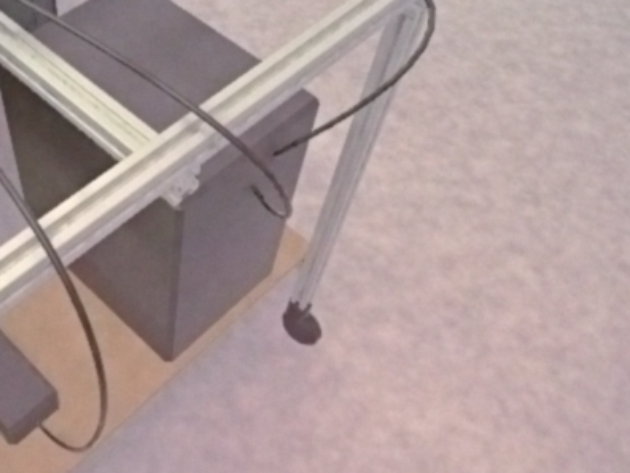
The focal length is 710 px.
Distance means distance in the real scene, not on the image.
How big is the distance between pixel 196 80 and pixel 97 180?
228 mm

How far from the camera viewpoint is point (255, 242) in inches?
25.89

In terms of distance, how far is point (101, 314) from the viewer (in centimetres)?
70.2

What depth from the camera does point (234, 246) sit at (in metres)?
0.617

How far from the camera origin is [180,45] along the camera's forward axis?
22.50 inches

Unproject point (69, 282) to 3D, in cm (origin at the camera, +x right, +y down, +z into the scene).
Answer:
(-11.0, 2.1, 30.0)

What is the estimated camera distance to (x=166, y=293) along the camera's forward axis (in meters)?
0.580

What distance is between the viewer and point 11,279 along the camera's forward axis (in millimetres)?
303

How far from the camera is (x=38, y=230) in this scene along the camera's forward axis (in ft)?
0.964

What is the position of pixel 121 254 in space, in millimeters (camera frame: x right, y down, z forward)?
(-170, 15, 593)

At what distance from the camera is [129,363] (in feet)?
2.228

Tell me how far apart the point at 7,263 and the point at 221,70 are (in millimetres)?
297

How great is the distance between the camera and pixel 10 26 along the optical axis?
1.391 feet

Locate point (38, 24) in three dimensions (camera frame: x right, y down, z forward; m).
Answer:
(-0.441, -0.337, 1.057)
